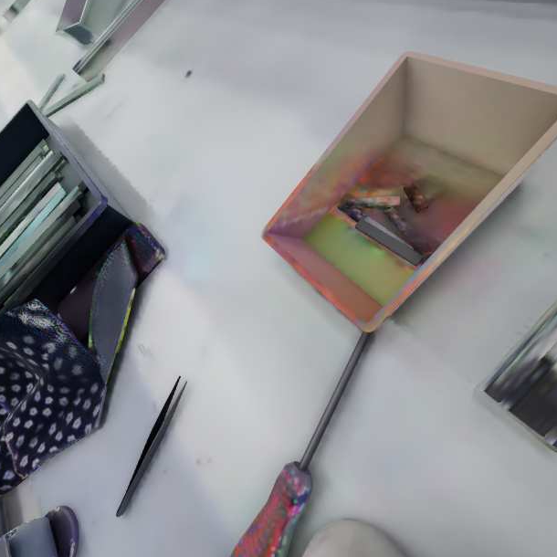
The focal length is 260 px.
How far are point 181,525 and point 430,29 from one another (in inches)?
20.03

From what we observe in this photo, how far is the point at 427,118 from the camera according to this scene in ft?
0.68

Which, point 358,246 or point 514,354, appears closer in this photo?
point 514,354

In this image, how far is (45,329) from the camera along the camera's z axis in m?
0.27

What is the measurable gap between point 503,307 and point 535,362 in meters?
0.04

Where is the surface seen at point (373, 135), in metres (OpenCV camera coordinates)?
(0.078, -0.117, 0.215)

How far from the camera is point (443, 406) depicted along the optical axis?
0.551 ft

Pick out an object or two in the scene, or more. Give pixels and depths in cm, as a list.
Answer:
- pale grey bar [15,235]: 44.3 cm
- red screwdriver [267,555]: 15.4 cm
- navy polka dot pouch [30,389]: 31.0 cm
- pale pink box [481,112]: 17.4 cm
- metal tweezers [151,448]: 22.5 cm

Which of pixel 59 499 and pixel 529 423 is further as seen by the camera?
pixel 59 499

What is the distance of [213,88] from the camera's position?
38.2cm

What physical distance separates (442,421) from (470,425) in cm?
1.5

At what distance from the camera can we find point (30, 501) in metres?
0.27

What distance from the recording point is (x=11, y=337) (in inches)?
10.57

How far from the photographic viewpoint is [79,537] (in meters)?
0.23

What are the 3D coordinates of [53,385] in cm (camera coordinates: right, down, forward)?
(-23.9, 11.4, 28.2)

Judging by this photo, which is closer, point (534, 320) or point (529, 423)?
point (529, 423)

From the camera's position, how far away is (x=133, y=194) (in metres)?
0.37

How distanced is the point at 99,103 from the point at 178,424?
1.932 feet
